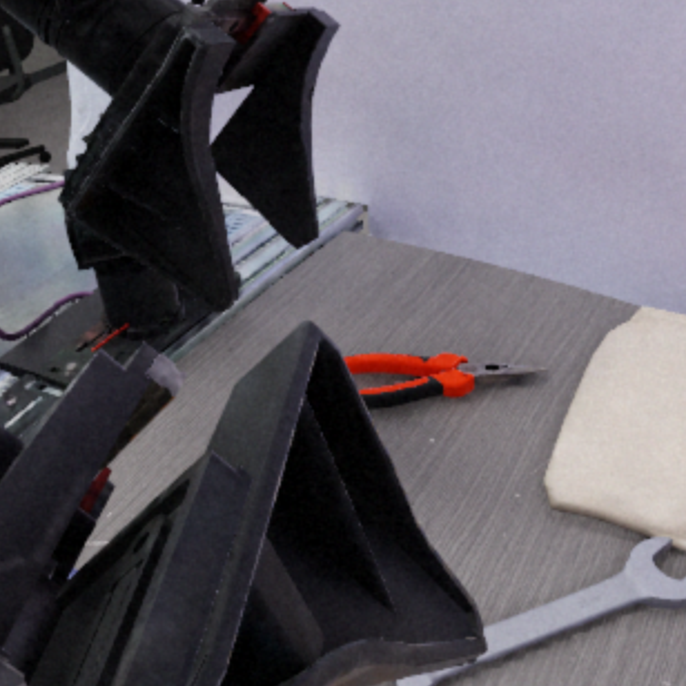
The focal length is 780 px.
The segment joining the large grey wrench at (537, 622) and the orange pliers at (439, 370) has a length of 0.23 m.
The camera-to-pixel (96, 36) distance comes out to 0.32 m.
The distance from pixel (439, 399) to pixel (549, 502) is 0.12 m.
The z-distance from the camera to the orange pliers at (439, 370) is 0.58 m.
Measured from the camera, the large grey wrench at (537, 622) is 0.39 m away.
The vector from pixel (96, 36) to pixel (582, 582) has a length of 0.38 m.
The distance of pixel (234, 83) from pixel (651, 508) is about 0.34 m.
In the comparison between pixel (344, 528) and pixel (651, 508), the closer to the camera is pixel (344, 528).
